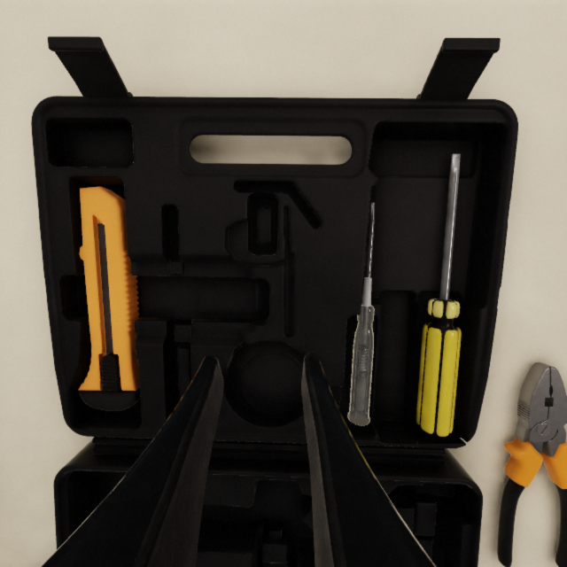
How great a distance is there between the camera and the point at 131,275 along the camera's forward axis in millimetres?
164

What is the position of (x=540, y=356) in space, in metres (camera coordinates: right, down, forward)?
(0.184, 0.052, 0.182)

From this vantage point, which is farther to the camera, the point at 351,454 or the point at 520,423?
the point at 520,423

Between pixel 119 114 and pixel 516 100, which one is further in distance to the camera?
pixel 516 100

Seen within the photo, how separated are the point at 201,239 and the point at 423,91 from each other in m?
0.146

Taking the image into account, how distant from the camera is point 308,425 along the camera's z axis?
0.310 ft

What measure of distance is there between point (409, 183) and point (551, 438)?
0.200 meters

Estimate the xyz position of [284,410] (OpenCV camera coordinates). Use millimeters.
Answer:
(1, 89, 178)

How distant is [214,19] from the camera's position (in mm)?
170

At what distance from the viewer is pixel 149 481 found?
0.216 feet

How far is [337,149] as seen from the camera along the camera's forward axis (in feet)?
0.572

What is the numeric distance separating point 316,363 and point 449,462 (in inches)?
5.82

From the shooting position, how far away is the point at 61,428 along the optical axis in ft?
0.632

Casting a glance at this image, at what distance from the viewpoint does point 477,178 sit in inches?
6.31

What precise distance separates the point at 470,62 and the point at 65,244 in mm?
241

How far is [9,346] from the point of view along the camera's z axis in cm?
18.9

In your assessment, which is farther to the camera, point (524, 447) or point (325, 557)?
point (524, 447)
